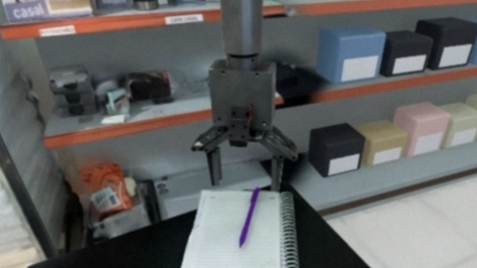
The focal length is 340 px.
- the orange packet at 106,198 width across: 0.14 m
